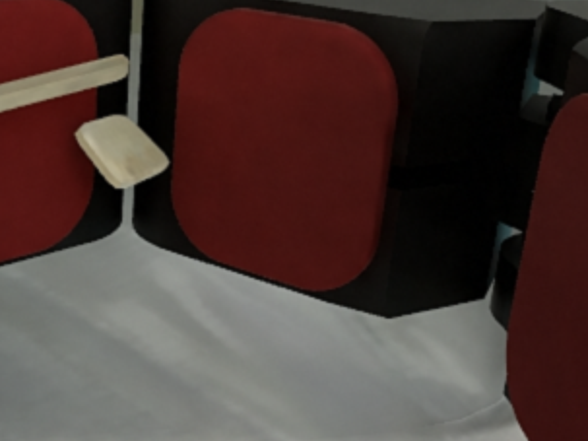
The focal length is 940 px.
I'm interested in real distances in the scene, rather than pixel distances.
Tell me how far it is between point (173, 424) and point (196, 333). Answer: Estimated: 0.04 metres.
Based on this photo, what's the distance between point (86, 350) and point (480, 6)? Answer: The distance is about 0.20 metres.
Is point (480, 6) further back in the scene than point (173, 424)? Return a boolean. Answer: False
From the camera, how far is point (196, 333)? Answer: Approximately 0.30 metres.
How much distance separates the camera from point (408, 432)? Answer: About 0.27 metres.
